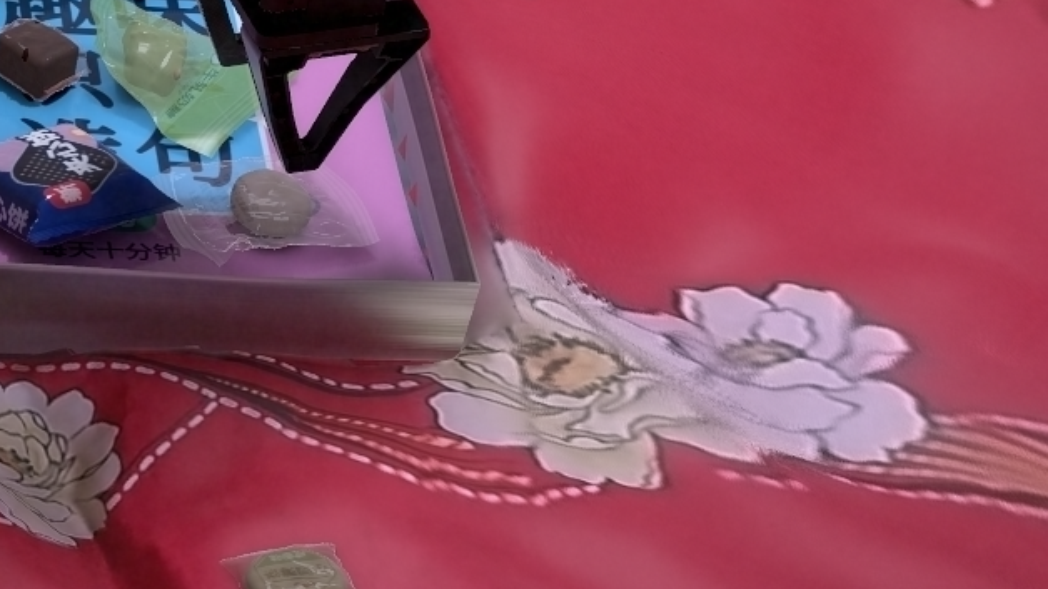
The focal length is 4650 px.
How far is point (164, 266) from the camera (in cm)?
176.5
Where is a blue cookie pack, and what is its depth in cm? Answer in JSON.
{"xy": [65, 184], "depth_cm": 175.4}
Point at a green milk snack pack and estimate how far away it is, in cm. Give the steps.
Location: (187, 92)
Endpoints: (93, 21), (241, 124)
Size in the image = √((241 - 93)² + (124 - 21)²) = 180 px
Actual size ≈ 7.2 cm
Depth = focal length · actual size / size in the image = 4650 · 7.2 / 180 = 186.0 cm
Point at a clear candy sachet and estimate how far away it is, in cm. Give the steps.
Location: (311, 206)
Endpoints: (165, 219), (355, 192)
Size in the image = √((355 - 165)² + (219 - 192)²) = 192 px
Actual size ≈ 7.7 cm
Depth = focal length · actual size / size in the image = 4650 · 7.7 / 192 = 186.5 cm
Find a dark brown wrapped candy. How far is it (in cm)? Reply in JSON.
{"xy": [32, 47], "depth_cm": 183.2}
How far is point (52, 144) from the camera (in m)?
1.78
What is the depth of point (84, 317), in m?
1.72
